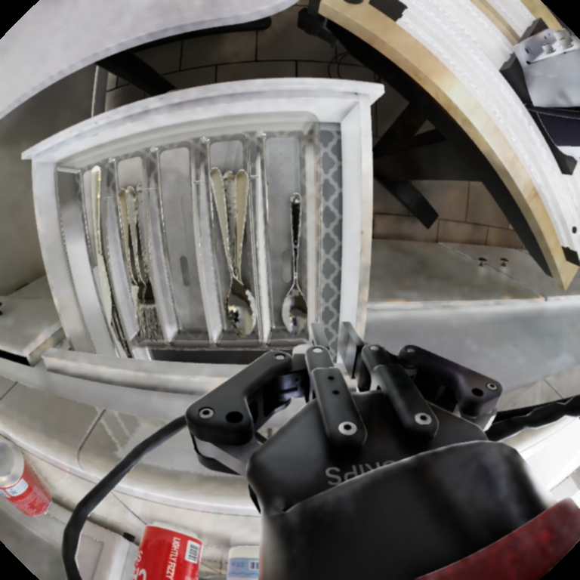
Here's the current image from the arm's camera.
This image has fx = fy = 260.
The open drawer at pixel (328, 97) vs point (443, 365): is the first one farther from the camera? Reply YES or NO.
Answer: YES.
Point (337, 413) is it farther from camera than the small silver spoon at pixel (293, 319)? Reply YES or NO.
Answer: NO.
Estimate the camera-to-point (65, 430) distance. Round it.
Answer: 0.14 meters.
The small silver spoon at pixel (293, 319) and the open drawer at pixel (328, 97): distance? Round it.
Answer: 0.26 meters.
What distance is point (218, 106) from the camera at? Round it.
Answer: 0.19 meters.
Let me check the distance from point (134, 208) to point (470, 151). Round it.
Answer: 0.47 meters.
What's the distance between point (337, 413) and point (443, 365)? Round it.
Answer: 0.06 meters.
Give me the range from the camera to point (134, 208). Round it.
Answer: 0.28 meters.
